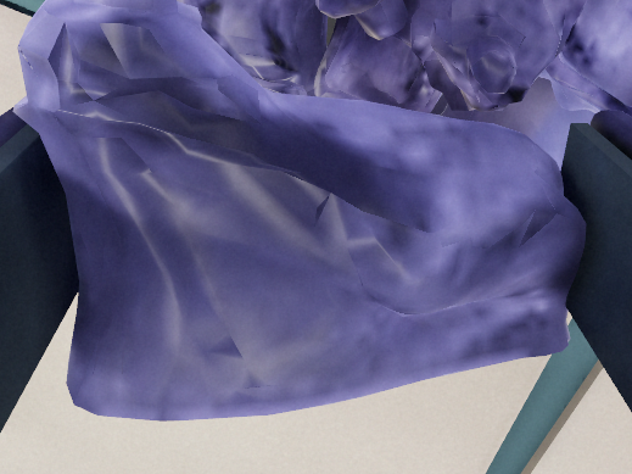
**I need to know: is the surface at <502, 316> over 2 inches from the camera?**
Yes.

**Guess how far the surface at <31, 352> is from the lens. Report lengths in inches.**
2.6 inches.

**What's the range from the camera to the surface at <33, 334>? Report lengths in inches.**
2.6 inches.

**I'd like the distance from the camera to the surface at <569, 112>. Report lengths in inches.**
6.3 inches.

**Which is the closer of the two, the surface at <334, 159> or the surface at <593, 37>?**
The surface at <334, 159>.

